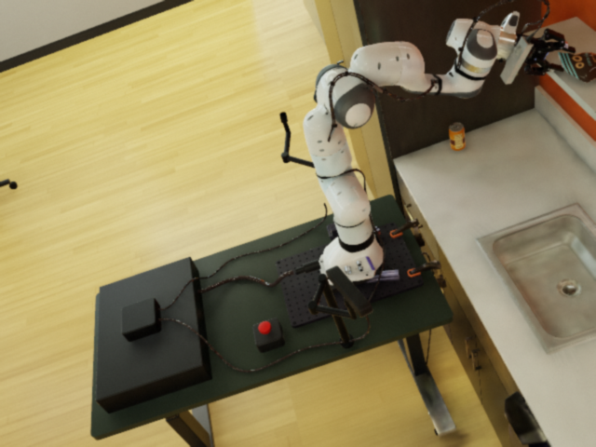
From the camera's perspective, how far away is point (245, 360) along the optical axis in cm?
195.4

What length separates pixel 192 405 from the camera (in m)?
1.895

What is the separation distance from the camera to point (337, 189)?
5.778 feet

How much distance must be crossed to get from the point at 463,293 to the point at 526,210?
1.231 ft

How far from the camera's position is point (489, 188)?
87.04 inches

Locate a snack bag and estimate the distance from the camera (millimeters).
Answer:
(569,61), 1701 millimeters

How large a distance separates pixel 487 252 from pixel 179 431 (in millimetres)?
1408

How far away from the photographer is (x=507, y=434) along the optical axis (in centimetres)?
213.6

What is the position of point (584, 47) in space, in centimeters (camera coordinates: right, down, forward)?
(85.5, -52.7, 180.8)

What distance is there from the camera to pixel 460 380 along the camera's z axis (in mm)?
2662

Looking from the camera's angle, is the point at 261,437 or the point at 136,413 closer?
the point at 136,413

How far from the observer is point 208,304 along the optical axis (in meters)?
2.157

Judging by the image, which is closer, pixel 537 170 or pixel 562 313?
pixel 562 313

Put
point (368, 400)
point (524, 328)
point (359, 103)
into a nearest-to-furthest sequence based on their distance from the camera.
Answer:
1. point (359, 103)
2. point (524, 328)
3. point (368, 400)

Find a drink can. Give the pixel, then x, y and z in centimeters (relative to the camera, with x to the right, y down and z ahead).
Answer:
(456, 137), at (60.9, -33.1, 232.5)

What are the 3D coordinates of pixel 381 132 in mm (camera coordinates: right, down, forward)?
(321, -350, 2337)

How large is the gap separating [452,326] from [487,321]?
65.0cm

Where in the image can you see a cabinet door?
(489, 382)

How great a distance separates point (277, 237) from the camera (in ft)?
7.532

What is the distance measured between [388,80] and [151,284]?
1135 mm
